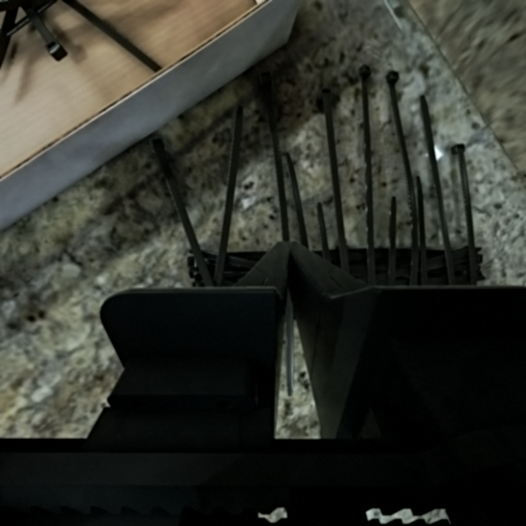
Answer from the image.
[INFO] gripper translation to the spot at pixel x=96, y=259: 0.109 m to the left / 0.018 m down / 0.024 m forward
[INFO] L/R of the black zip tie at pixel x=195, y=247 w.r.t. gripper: left
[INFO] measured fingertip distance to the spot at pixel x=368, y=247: 0.070 m
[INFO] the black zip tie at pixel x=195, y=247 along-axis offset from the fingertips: 0.020 m
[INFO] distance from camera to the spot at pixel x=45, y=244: 0.138 m
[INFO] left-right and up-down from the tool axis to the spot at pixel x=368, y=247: 0.056 m to the right / 0.017 m down
